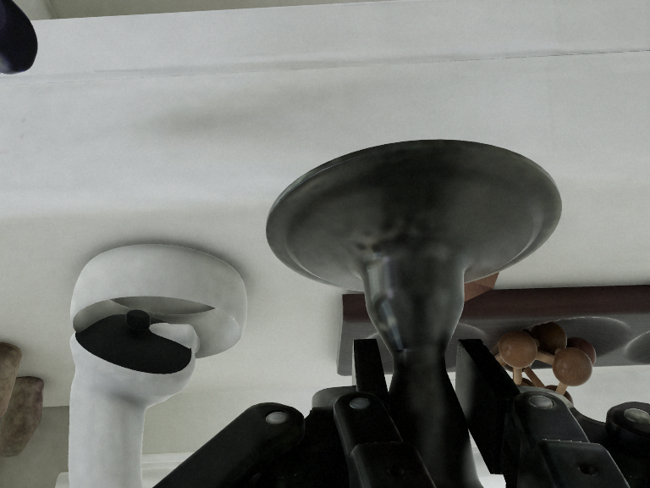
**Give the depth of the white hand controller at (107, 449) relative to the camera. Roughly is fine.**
It's roughly 25 centimetres from the lens.

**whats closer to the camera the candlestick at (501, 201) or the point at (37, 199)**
The candlestick at (501, 201) is nearer.

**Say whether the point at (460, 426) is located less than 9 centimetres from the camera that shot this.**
no

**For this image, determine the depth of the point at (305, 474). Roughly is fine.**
Depth: 12 centimetres.

